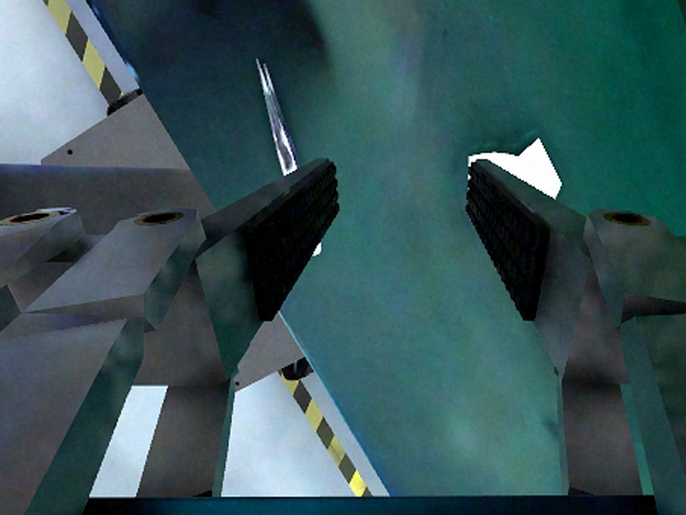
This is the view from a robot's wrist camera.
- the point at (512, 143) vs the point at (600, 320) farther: The point at (512, 143).
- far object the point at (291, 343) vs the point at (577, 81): The point at (291, 343).
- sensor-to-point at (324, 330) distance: 0.27 m.
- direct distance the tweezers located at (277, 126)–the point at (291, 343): 0.55 m.
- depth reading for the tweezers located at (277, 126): 0.23 m.
